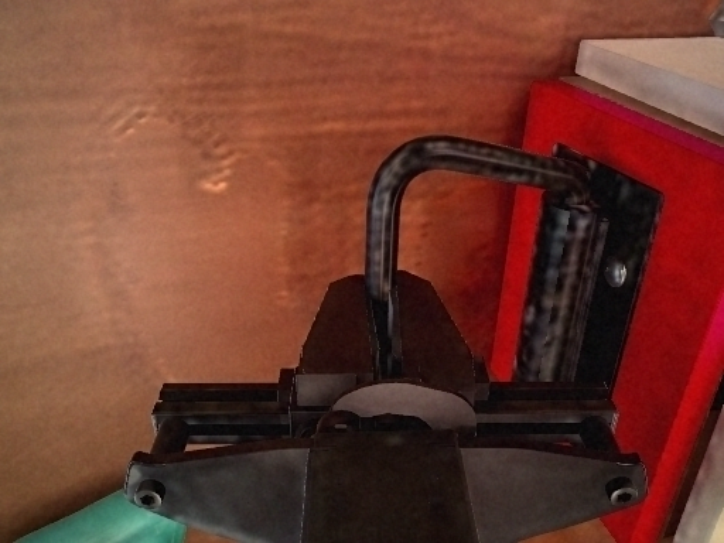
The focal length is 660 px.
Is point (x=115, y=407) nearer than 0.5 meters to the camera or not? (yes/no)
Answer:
yes
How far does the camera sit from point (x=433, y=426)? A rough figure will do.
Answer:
I'd say 0.13 meters.
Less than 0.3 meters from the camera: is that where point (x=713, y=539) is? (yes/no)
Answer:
yes
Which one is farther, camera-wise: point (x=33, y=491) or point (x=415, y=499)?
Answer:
point (x=33, y=491)
